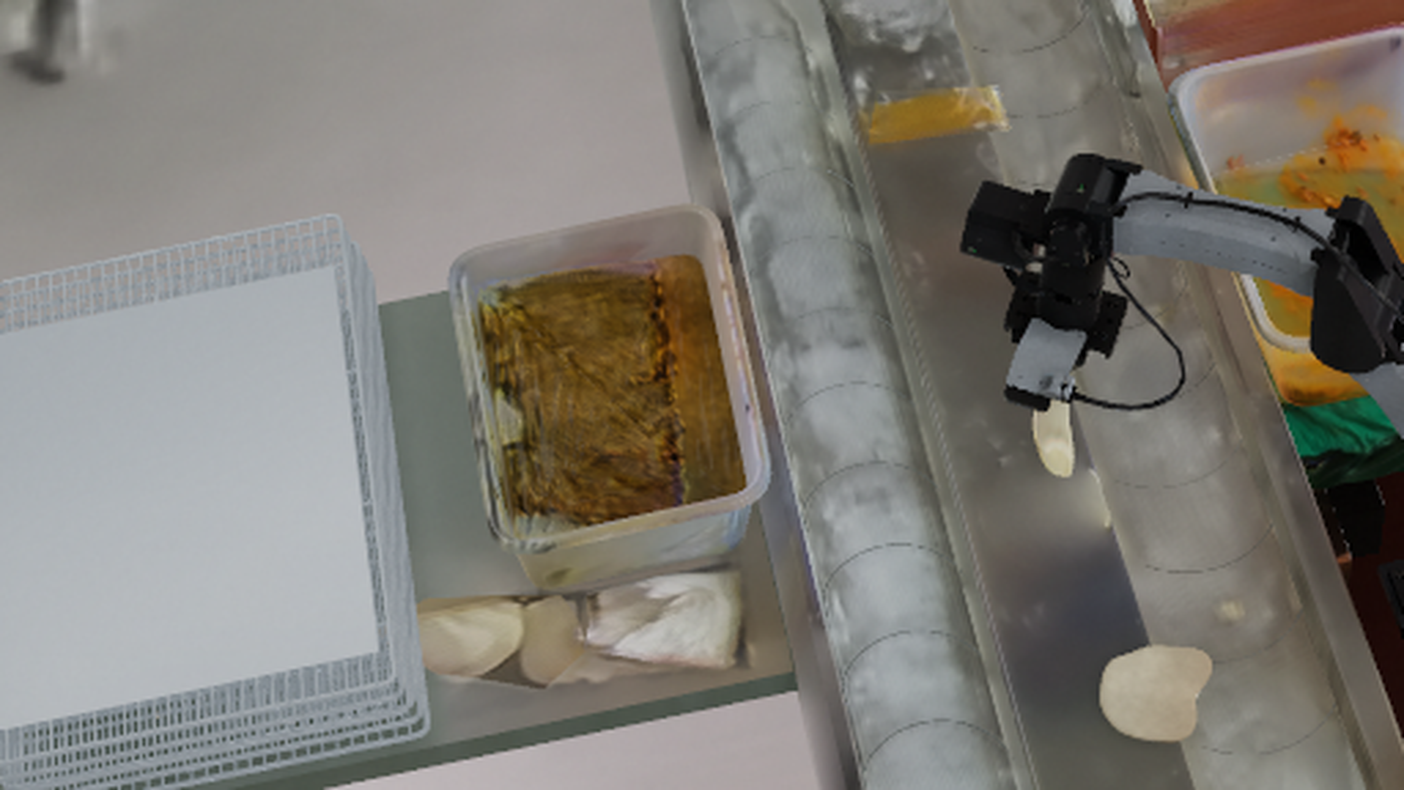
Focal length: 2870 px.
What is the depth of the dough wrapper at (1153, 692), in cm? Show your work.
Actual size ≈ 8.6 cm
Opposite edges: (1099, 688), (1195, 696)
Size in the image = √((1195 - 1099)² + (696 - 688)²) = 96 px
Distance = focal length × actual size / size in the image = 2870 × 8.6 / 96 = 257.1 cm
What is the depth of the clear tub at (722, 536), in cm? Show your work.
Actual size ≈ 27.8 cm
Opposite edges: (471, 425), (750, 369)
Size in the image = √((750 - 471)² + (425 - 369)²) = 285 px
Distance = focal length × actual size / size in the image = 2870 × 27.8 / 285 = 280.0 cm
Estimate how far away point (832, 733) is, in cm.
262.7
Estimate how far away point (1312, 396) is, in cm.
281.1
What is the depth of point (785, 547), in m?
2.772
